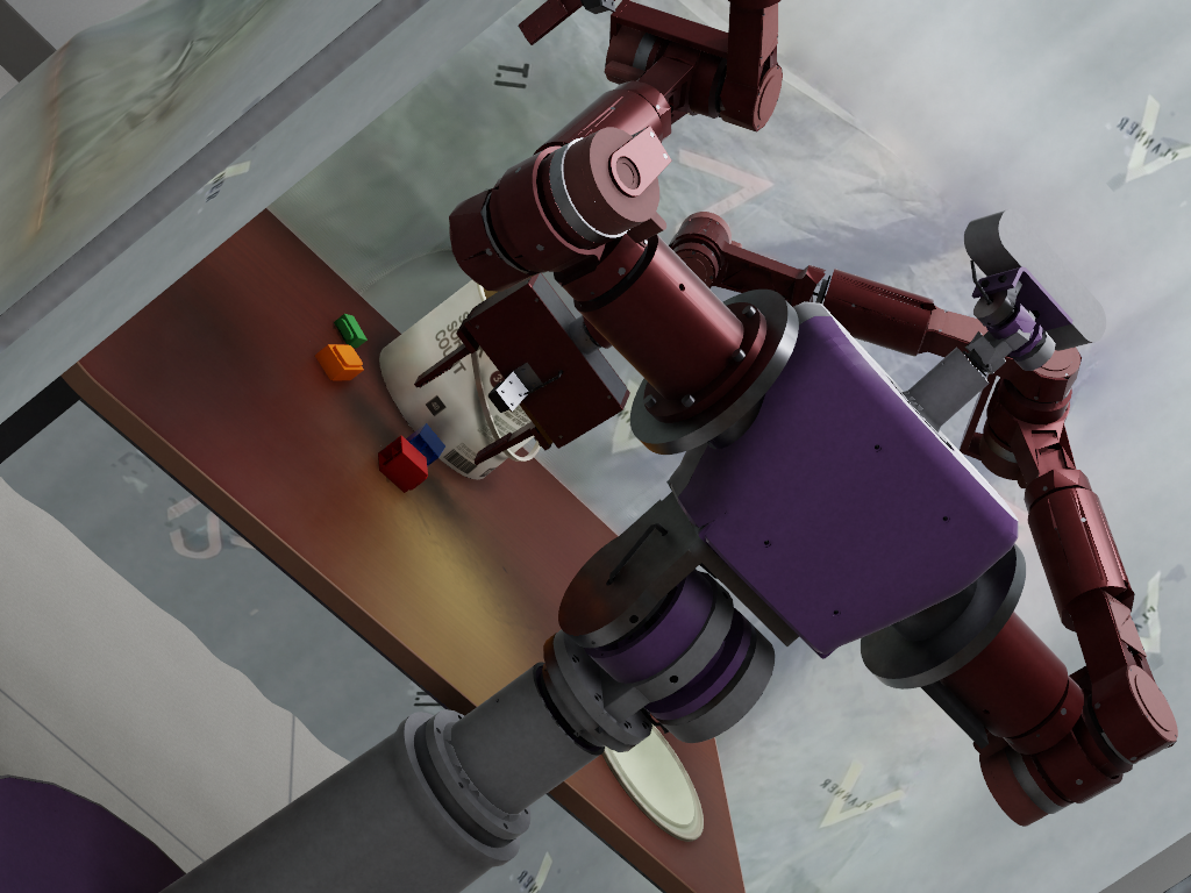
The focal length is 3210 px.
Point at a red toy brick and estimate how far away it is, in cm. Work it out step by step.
Position in the image: (391, 464)
Endpoints: (386, 447), (420, 482)
Apparent span = √((420 − 386)² + (482 − 447)²) = 49 px
True span ≈ 5.1 cm
Distance = focal length × true span ÷ apparent span = 3210 × 5.1 ÷ 49 = 334.1 cm
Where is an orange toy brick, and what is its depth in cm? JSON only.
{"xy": [339, 361], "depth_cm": 321.5}
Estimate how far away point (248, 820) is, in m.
4.174
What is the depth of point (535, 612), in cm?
328.8
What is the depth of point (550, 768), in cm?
287.5
